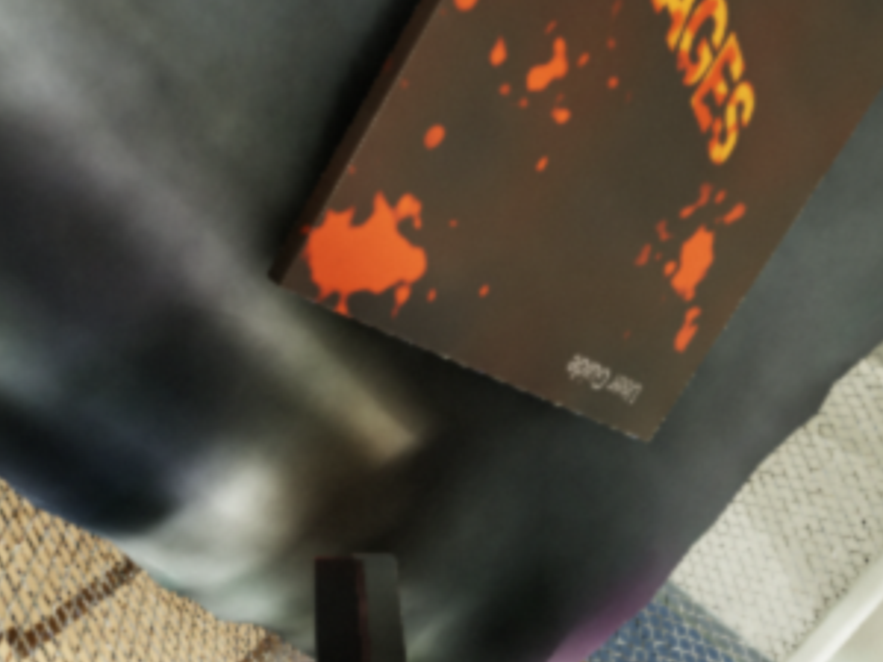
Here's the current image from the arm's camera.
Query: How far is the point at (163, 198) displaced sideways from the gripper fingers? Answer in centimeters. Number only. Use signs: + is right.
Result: -3.1
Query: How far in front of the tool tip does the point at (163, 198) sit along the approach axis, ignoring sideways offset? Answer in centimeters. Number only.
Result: 6.2
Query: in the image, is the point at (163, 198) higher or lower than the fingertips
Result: higher
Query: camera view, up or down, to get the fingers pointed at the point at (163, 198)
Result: up
